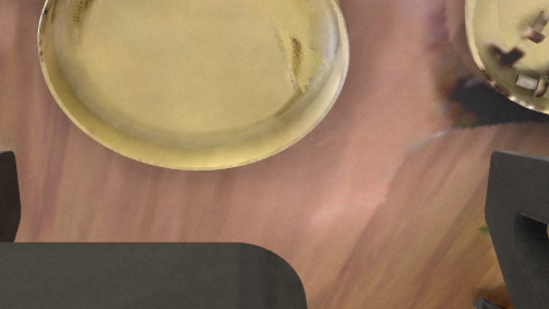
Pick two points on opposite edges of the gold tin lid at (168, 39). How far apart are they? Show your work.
Physical size ≈ 7.1 cm
Opposite edges: (38, 39), (350, 39)
Apparent size = 350 − 38 = 312 px
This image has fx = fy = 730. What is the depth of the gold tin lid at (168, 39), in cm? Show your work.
Distance from the camera = focal length × physical size / apparent size = 730 × 7.1 / 312 = 16.6 cm
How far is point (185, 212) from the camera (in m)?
0.211
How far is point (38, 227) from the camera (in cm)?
21.4
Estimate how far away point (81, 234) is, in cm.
21.6
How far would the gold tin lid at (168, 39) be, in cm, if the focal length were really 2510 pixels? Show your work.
Distance from the camera = focal length × physical size / apparent size = 2510 × 7.1 / 312 = 57.1 cm
